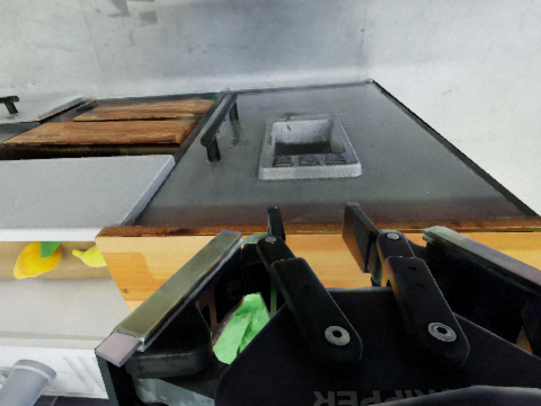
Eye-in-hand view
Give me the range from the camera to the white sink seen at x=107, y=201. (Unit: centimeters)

Roughly 26.9 centimeters.

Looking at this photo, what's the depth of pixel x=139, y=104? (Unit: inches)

Roughly 27.2 inches.

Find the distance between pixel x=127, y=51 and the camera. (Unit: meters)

Roughly 0.662 meters.

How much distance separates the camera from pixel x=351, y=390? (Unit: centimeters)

Roughly 6.4 centimeters.

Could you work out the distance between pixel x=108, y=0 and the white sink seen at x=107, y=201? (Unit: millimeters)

Roughly 585 millimeters.

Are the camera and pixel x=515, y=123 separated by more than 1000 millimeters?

Nope.

